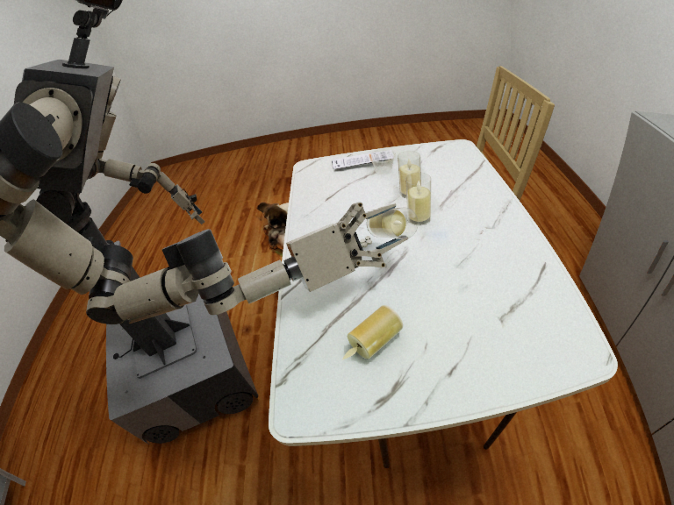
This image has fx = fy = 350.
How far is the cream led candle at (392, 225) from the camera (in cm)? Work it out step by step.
Real size ~ 4.9 cm
Edges: (392, 208), (392, 238)
Size in pixels = 238 - 208 = 30 px
Distance = focal length * real size / size in pixels = 350 * 4.9 / 30 = 57.2 cm
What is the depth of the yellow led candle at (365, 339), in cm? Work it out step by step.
Real size ~ 10.4 cm
Edges: (343, 359), (396, 312)
Size in pixels = sqrt((396 - 343)**2 + (359 - 312)**2) = 71 px
Distance = focal length * real size / size in pixels = 350 * 10.4 / 71 = 51.3 cm
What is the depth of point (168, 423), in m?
1.053
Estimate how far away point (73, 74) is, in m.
0.497
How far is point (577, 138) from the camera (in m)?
1.773
